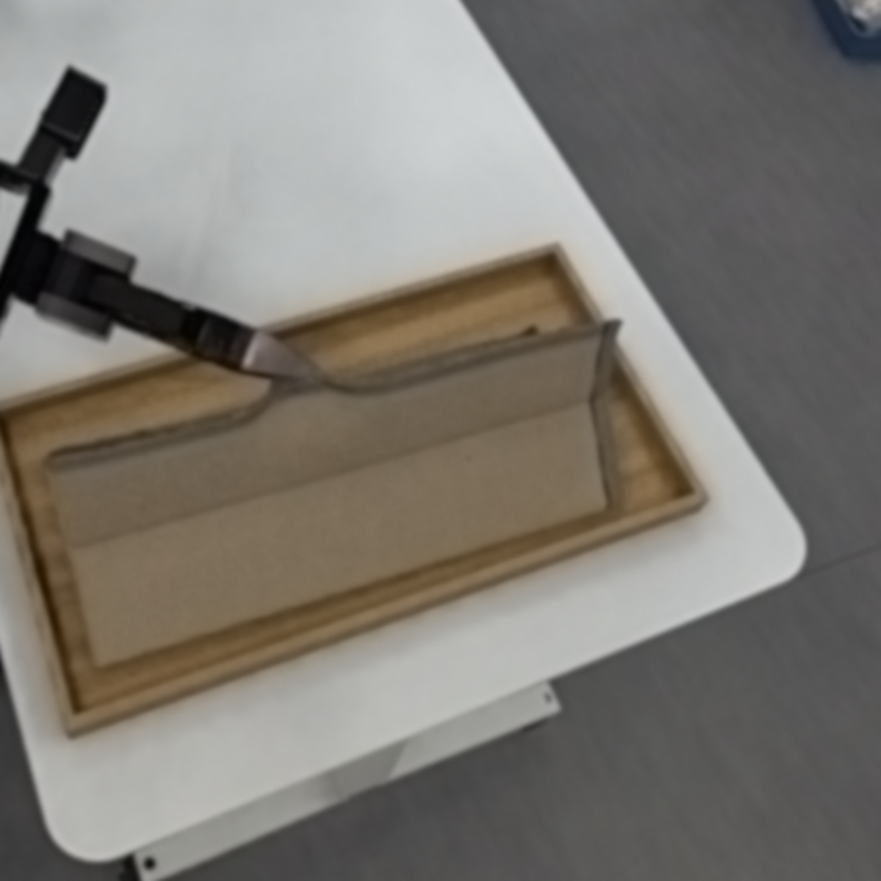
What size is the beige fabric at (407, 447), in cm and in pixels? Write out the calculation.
Real size ≈ 41.0 cm
Edge pixels: (68, 553), (609, 385)
Apparent size = √((609 - 68)² + (553 - 385)²) = 566 px
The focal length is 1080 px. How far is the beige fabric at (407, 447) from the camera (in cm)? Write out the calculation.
Distance from the camera = focal length × real size / apparent size = 1080 × 41.0 / 566 = 78.2 cm
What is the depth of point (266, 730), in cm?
74.4
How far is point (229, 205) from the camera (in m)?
0.97
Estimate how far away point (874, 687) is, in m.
1.61
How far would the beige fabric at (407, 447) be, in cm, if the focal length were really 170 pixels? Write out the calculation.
Distance from the camera = focal length × real size / apparent size = 170 × 41.0 / 566 = 12.3 cm
